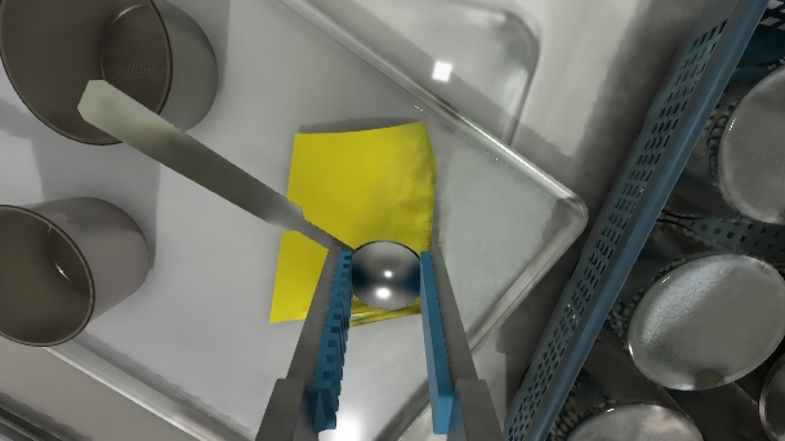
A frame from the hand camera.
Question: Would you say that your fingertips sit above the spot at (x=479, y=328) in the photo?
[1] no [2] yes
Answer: 2

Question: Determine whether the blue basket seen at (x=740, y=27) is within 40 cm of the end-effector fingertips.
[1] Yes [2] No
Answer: 1

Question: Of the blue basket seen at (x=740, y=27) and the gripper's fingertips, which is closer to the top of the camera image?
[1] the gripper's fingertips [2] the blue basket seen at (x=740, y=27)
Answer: 2

